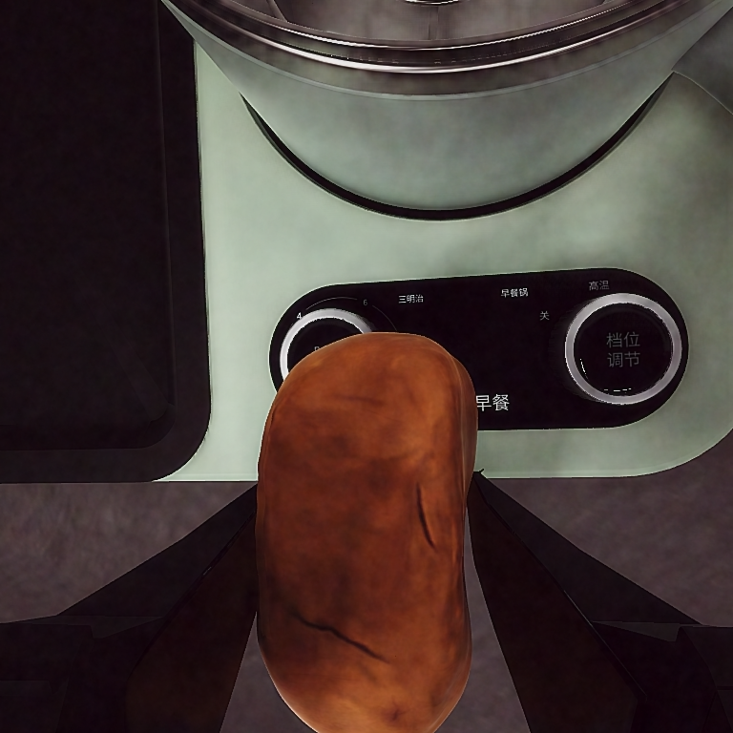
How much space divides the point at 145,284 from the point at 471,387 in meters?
0.14

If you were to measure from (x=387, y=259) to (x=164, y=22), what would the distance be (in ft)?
0.38

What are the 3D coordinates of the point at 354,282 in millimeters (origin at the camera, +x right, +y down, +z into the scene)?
(-4, -29, 173)

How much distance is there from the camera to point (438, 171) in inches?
5.12

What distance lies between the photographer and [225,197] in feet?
0.58

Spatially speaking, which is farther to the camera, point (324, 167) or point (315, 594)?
point (324, 167)

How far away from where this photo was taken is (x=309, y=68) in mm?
88

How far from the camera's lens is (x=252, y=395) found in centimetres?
17.9

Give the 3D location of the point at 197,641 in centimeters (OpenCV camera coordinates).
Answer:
(-2.8, 4.5, 8.3)

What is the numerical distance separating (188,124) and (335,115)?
0.10m

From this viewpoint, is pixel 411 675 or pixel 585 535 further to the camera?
pixel 585 535

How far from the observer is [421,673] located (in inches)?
3.83

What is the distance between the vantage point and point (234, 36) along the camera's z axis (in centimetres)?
8.9

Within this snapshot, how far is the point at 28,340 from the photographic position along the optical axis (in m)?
0.20

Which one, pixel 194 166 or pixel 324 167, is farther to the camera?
pixel 194 166

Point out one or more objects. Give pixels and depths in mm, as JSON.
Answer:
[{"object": "orange brown food", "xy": [391, 409], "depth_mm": 99}, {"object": "small green pot", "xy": [523, 104], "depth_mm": 94}]

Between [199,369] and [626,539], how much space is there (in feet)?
0.63

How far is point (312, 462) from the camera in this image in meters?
0.10
